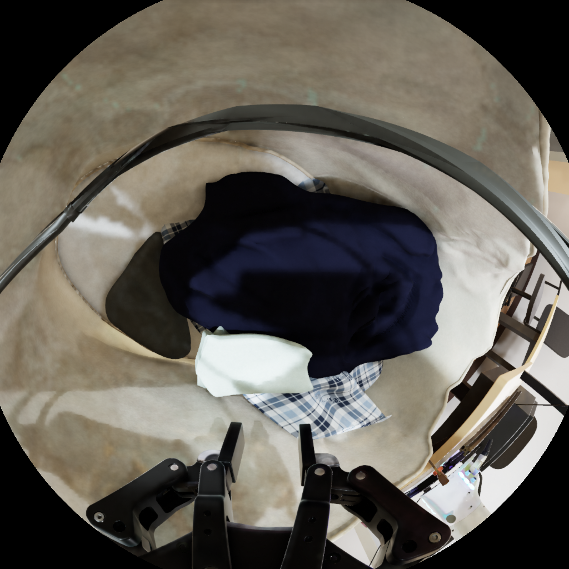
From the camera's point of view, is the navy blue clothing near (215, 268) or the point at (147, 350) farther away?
the point at (147, 350)
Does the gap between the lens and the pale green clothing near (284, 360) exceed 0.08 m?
yes
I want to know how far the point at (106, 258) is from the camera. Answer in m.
0.215 m
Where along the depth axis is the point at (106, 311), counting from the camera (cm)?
24.7 cm
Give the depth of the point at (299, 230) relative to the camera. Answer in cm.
19.1 cm
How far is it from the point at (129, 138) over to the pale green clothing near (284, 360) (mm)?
210 mm
